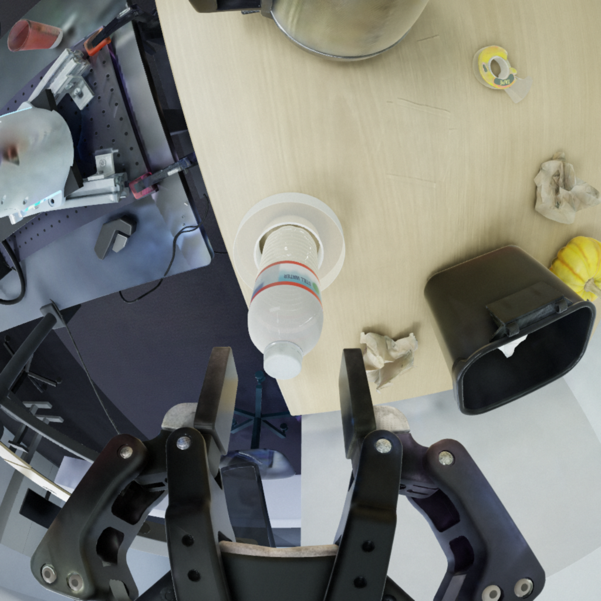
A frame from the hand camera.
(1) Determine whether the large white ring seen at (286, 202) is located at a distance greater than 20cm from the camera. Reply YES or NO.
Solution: YES
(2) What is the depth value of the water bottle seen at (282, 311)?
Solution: From the lens, the water bottle seen at (282, 311) is about 21.9cm away.
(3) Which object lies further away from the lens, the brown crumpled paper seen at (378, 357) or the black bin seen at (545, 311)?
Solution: Measured from the camera, the farther of the brown crumpled paper seen at (378, 357) and the black bin seen at (545, 311) is the brown crumpled paper.
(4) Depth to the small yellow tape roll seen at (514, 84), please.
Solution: The distance between the lens and the small yellow tape roll seen at (514, 84) is 21.6cm.
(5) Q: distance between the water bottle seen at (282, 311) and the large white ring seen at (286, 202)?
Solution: The vector from the water bottle seen at (282, 311) to the large white ring seen at (286, 202) has a length of 13.7cm.
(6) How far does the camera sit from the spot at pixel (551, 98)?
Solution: The scene depth at the spot at pixel (551, 98) is 22.5cm.
